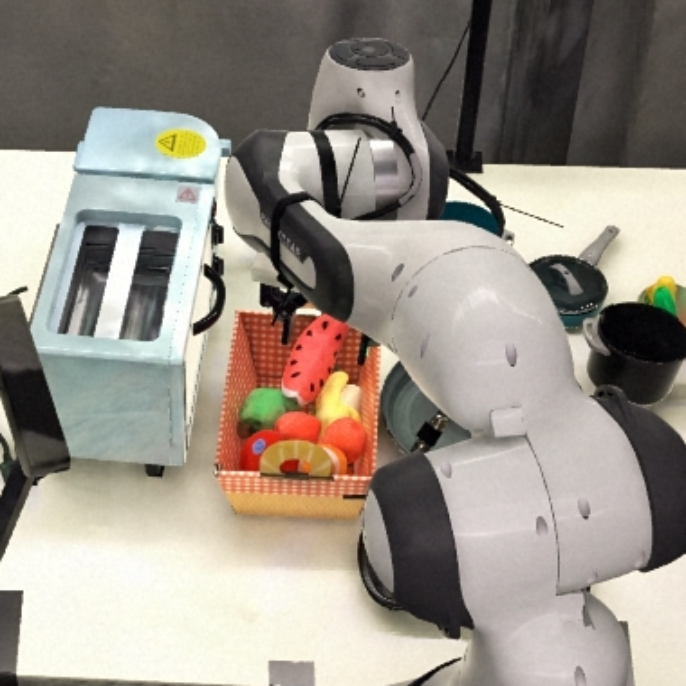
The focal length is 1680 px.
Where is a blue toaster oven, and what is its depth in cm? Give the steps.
Position in the image: (141, 228)
Edge pixels: (45, 264), (223, 309)
Span in pixels = sqrt((223 - 45)**2 + (309 - 264)**2) = 184 px
Physical span ~ 21.6 cm
Depth = focal length * physical span / span in pixels = 1680 * 21.6 / 184 = 197.2 cm
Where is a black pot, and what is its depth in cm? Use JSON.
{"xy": [647, 370], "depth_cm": 201.3}
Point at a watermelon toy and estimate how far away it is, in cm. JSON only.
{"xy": [309, 352], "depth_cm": 201.3}
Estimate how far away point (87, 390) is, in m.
1.905
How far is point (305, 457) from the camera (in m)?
1.869
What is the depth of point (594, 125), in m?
2.970
